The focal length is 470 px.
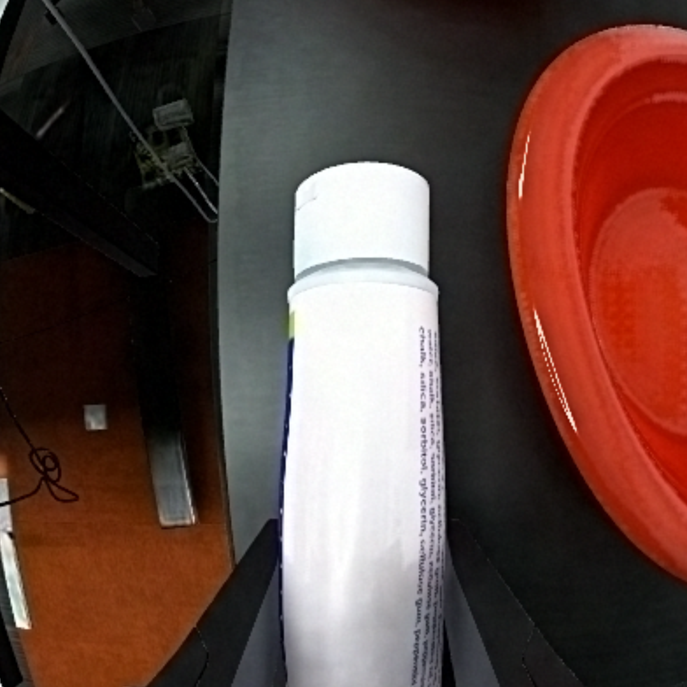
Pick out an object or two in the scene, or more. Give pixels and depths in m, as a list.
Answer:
- toothpaste tube [358, 410]: 0.083 m

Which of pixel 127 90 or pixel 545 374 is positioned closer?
pixel 545 374

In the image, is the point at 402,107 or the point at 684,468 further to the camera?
the point at 402,107

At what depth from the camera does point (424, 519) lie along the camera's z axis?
0.278 feet

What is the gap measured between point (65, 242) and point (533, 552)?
43.36 inches

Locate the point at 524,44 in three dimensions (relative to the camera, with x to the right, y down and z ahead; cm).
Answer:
(7.1, -12.4, 15.8)

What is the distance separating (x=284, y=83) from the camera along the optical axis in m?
0.16

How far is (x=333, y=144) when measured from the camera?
0.15 metres

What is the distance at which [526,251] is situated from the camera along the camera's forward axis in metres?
0.09

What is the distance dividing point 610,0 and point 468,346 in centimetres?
19.3

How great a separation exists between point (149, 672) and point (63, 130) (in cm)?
129.9

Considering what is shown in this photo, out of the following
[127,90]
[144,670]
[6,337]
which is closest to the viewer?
[144,670]

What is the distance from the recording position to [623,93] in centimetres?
10.7

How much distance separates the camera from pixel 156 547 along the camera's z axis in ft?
2.75

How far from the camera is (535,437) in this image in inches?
5.34

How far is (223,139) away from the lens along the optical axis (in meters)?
0.15

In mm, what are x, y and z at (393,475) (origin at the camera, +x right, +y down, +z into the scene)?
(9, 24, 82)

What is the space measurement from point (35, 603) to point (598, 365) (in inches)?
48.07
